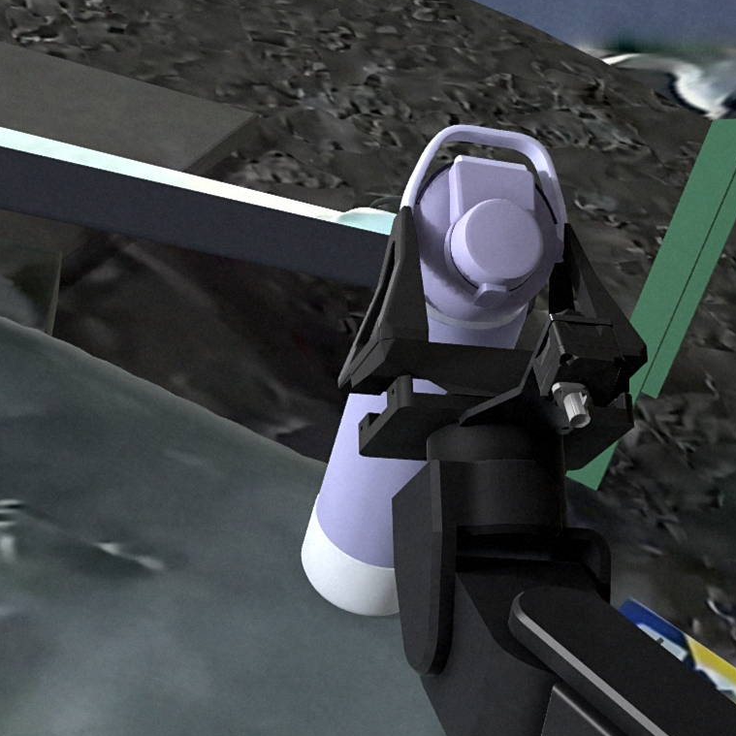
Prompt: Of pixel (490, 285) and pixel (544, 706), which sits deeper in the scene?
A: pixel (490, 285) B: pixel (544, 706)
Response: A

Prompt: Compute the norm of the vector from pixel (511, 688) to the lavender bottle lid at (473, 235).
A: 9.6 centimeters B: 20.3 centimeters
Response: B

Prompt: Who is nearer to the camera, pixel (511, 688) or the lavender bottle lid at (473, 235)?
A: pixel (511, 688) B: the lavender bottle lid at (473, 235)
Response: A

Prompt: please estimate depth for pixel (459, 413)
A: 19.5 centimeters B: 38.4 centimeters C: 148.8 centimeters D: 75.6 centimeters
Response: D

